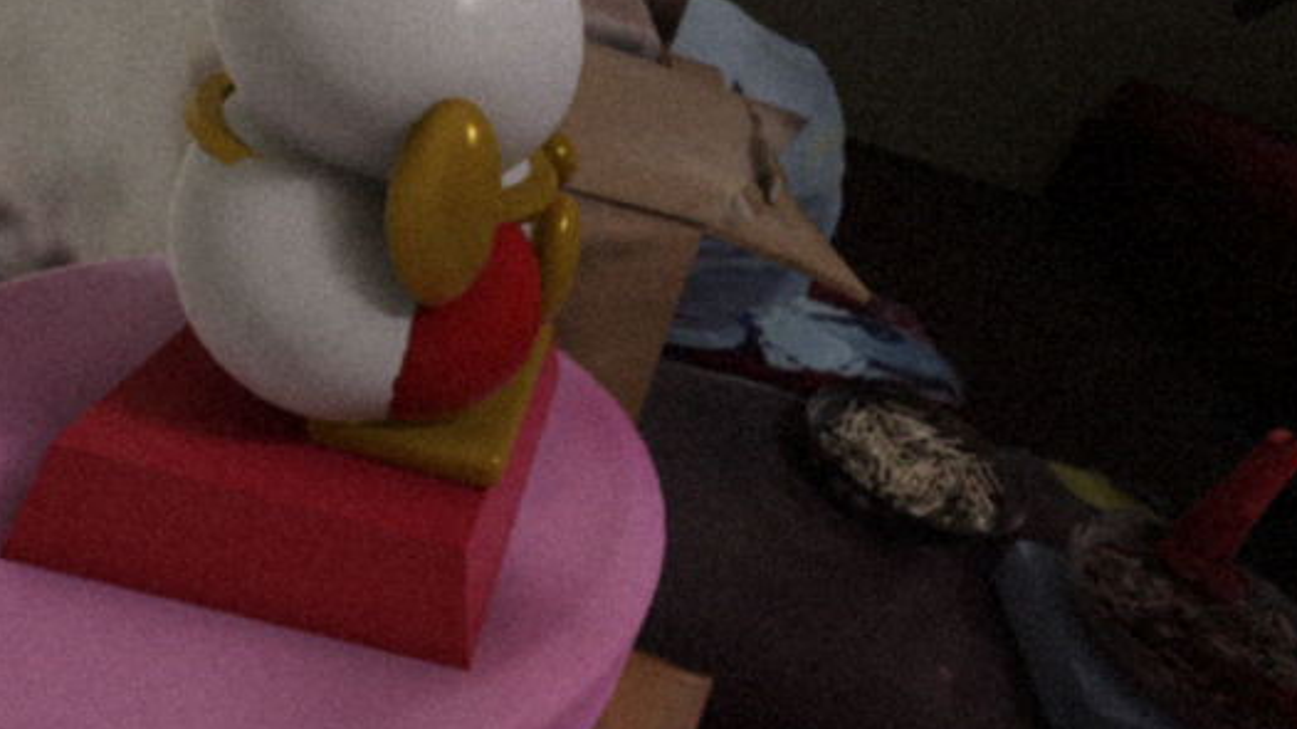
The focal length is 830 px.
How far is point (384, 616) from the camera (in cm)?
10.8
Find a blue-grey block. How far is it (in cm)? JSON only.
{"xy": [1112, 717], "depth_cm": 36.3}
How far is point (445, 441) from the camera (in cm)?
11.3
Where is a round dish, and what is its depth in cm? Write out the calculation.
Pixel: (925, 530)
Endpoints: (806, 405), (1014, 530)
Apparent size = √((1014 − 806)² + (530 − 405)²) = 243 px
True size ≈ 14.0 cm
Depth = focal length × true size ÷ apparent size = 830 × 14.0 ÷ 243 = 47.8 cm
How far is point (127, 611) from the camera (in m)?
0.10
